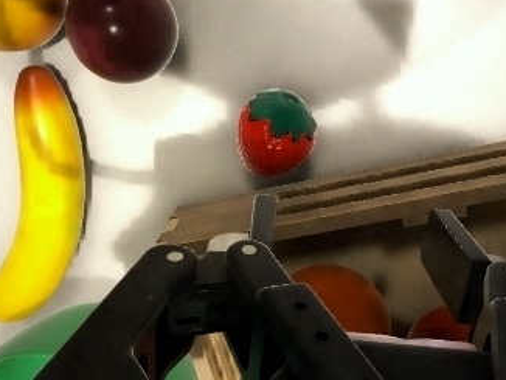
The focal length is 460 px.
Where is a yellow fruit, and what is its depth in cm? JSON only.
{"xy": [8, 5], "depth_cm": 20.6}
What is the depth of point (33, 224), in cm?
25.8
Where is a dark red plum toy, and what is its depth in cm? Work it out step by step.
Position in the image: (118, 45)
Edges: (65, 27), (178, 27)
Size in the image = 178 - 65 = 113 px
Actual size ≈ 5.2 cm
Depth = focal length * actual size / size in the image = 460 * 5.2 / 113 = 21.2 cm
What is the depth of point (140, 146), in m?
0.277
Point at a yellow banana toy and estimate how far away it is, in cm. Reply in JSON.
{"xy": [58, 238], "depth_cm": 26.4}
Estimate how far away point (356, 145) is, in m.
0.269
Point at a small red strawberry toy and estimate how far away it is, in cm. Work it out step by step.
Position in the image: (266, 146)
Edges: (277, 88), (277, 176)
Size in the image = 176 - 88 = 88 px
Actual size ≈ 4.6 cm
Depth = focal length * actual size / size in the image = 460 * 4.6 / 88 = 24.0 cm
